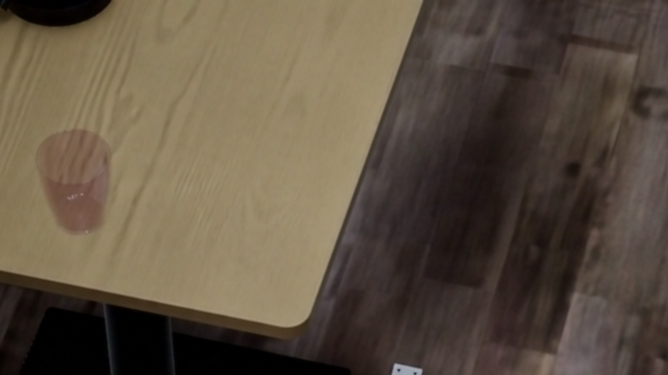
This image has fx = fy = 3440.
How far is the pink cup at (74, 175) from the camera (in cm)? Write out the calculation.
Actual size ≈ 11.0 cm
Endpoints: (74, 128), (74, 234)
Size in pixels = 234 - 128 = 106 px
Distance = focal length · actual size / size in pixels = 3440 · 11.0 / 106 = 357.0 cm
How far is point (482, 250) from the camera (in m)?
4.50
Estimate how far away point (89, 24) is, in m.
3.73
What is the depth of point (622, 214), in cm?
454.2
